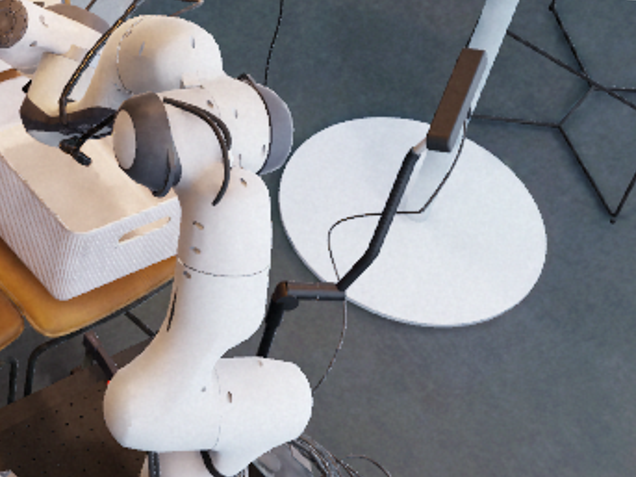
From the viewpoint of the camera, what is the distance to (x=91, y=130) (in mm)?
2325

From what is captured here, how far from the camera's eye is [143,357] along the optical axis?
2.298 m

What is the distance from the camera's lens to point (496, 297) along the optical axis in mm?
4113

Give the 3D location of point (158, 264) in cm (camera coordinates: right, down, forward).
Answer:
(-24.9, 4.0, 303.7)

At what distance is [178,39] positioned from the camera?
7.515ft

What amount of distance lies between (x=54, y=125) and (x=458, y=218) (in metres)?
1.831

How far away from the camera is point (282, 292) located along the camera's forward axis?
8.878ft

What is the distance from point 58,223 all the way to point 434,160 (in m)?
1.417

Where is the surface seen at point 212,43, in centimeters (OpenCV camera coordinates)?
(-12.6, -23.1, 231.4)

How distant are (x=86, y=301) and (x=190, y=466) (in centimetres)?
60.6

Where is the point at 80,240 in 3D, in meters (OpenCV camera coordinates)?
(-0.343, 0.002, 2.801)

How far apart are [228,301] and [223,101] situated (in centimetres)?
23.3

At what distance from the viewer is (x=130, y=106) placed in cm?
223.0

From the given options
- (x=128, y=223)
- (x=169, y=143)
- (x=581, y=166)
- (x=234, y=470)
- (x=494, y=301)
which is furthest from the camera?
(x=581, y=166)

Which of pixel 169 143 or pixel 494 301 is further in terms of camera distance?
pixel 494 301

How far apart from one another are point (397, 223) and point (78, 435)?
61.61 inches

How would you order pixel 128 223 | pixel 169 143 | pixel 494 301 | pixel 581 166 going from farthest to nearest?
pixel 581 166
pixel 494 301
pixel 128 223
pixel 169 143

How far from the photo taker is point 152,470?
92.95 inches

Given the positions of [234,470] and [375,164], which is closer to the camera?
[234,470]

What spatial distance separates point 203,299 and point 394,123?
7.212 ft

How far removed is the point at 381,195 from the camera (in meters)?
4.231

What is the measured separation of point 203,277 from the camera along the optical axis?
7.314 feet

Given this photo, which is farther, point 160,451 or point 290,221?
point 290,221
